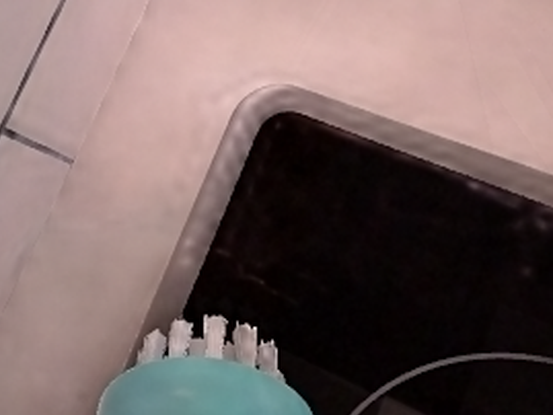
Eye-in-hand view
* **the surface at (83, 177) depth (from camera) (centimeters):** 11.0
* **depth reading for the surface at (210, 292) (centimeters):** 10.6
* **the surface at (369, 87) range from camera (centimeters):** 11.7
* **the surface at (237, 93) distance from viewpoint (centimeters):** 11.5
